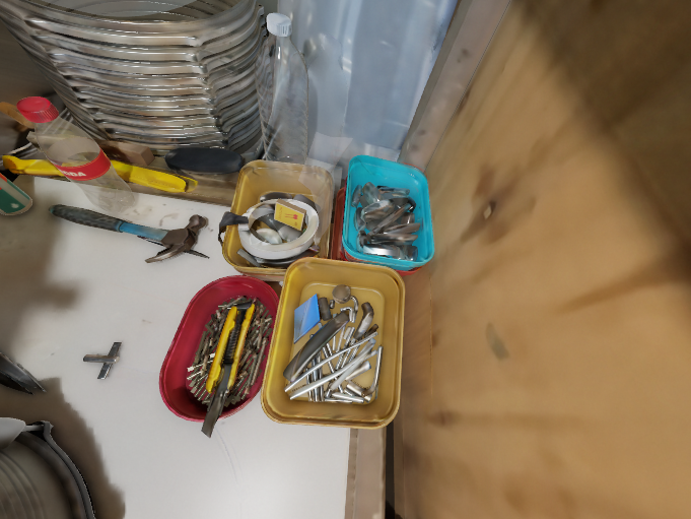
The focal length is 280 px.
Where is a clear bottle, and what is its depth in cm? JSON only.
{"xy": [63, 135], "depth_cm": 36.5}
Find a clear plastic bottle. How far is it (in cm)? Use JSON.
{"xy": [276, 94], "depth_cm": 40.7}
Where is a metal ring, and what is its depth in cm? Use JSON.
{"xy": [211, 101], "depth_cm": 47.8}
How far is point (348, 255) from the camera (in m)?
0.427
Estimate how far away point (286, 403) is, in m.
0.349
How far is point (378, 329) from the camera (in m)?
0.420
